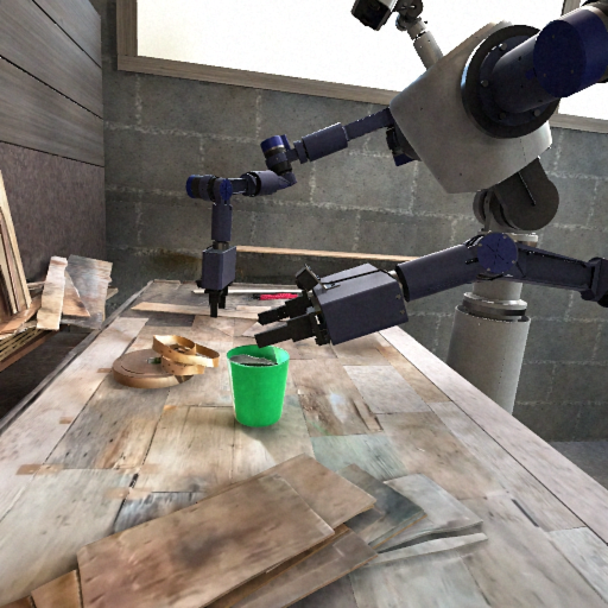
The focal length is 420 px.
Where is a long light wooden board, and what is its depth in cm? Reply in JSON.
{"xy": [42, 420], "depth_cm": 51.6}
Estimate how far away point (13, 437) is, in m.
0.478
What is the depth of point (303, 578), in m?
0.309
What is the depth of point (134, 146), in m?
1.436
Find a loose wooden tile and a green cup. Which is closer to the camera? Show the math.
Loose wooden tile: pixel (312, 569), depth ≈ 31.8 cm
Green cup: pixel (255, 392), depth ≈ 51.8 cm
Comparison: 31.8 < 51.8
Closer: loose wooden tile
